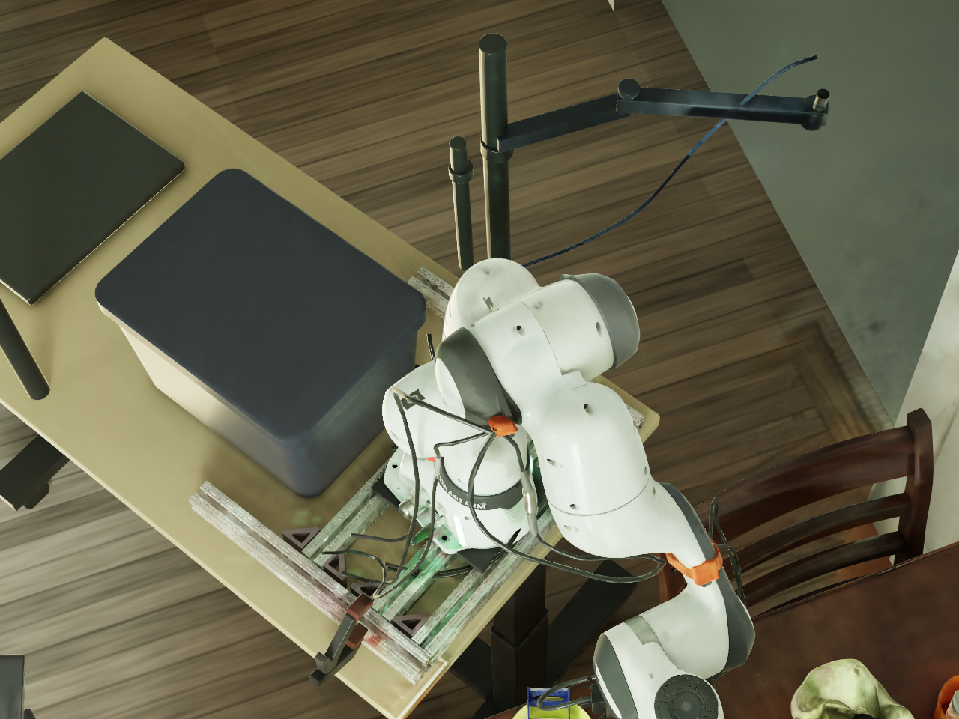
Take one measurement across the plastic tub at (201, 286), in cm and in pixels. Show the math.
Actual size ~ 34.5 cm
Opposite edges: (194, 416), (335, 233)
Apparent size = sqrt((335 - 194)**2 + (416 - 233)**2) = 231 px
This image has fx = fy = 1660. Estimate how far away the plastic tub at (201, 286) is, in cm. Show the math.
Depth = focal length * actual size / apparent size = 1660 * 34.5 / 231 = 247.9 cm
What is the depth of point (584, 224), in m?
3.54
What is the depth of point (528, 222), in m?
3.55
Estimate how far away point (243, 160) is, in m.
2.69
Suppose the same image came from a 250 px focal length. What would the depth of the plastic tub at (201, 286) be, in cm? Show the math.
Depth = focal length * actual size / apparent size = 250 * 34.5 / 231 = 37.3 cm
